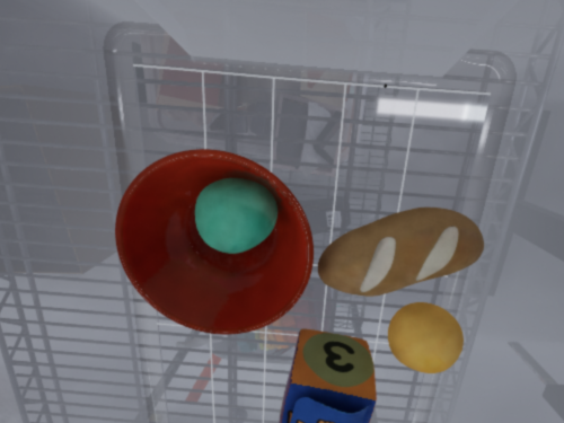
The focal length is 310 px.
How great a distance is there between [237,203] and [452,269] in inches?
7.05

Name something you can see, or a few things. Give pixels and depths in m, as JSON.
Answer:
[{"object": "green ball", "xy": [232, 220], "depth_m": 0.233}, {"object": "colourful toy cube", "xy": [325, 364], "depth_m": 0.270}, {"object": "yellow ball", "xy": [408, 332], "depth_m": 0.257}, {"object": "brown oval toy", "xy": [407, 261], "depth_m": 0.235}]

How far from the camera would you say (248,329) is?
270mm

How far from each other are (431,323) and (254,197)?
0.184 meters

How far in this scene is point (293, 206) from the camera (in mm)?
235

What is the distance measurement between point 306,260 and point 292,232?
36 millimetres

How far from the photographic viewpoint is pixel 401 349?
0.859 feet

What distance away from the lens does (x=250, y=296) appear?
0.971ft

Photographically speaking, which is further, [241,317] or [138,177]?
[241,317]

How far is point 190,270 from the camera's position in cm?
30.6

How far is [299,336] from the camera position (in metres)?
0.309

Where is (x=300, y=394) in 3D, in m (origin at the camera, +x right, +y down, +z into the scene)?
(0.016, 0.155, 0.254)

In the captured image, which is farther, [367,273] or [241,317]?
[241,317]

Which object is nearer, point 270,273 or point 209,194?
point 209,194

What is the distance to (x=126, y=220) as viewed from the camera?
25.9 cm

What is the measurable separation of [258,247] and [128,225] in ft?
0.369

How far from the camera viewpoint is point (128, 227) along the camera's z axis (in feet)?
0.862

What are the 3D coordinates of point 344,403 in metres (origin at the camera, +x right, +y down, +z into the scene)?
(0.053, 0.163, 0.251)
